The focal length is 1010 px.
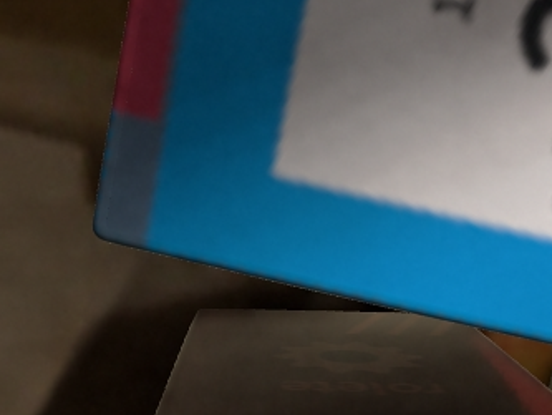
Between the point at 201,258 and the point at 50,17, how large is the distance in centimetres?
14.0

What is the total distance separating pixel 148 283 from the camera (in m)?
0.204

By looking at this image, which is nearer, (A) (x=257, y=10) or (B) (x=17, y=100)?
(A) (x=257, y=10)

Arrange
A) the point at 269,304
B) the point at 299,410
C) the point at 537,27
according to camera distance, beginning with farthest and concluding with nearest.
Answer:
the point at 269,304 → the point at 299,410 → the point at 537,27

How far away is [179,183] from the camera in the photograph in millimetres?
76

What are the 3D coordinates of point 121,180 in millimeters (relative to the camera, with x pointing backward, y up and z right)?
(-76, 2, -12)

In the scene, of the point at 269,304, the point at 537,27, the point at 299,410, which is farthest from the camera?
the point at 269,304

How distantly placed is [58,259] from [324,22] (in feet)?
0.462

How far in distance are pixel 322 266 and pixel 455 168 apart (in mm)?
12

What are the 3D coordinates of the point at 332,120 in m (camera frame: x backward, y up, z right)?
(-0.075, 0.006, 0.004)

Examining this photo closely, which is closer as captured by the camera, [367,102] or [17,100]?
[367,102]

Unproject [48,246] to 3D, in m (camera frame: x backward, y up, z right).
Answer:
(-0.205, -0.008, -0.046)

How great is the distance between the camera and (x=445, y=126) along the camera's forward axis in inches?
2.94

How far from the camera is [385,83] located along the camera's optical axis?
7.4 centimetres

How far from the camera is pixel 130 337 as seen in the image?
0.204m

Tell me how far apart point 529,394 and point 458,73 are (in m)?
0.075

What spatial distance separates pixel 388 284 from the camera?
0.251 ft

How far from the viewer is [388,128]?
0.075 m

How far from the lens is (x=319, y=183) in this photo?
7.6 centimetres

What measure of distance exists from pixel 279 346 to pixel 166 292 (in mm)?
46

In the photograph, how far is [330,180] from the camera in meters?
0.075
